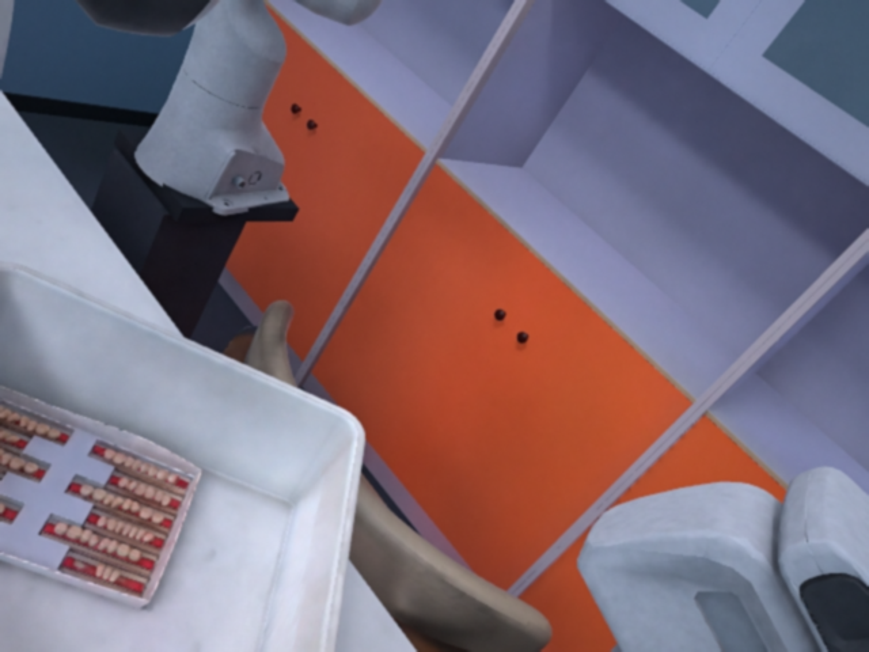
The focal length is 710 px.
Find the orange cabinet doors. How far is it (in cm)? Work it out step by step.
Position in the image: (429, 390)
Edges: (363, 282), (596, 499)
Span in the image = √((596 − 363)² + (499 − 282)²) = 318 px
Real span ≈ 76.5 cm
Depth = focal length × real span ÷ span in the image = 710 × 76.5 ÷ 318 = 170.8 cm
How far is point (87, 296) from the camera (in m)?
0.58
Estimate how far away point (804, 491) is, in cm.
25.5
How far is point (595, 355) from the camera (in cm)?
146.5
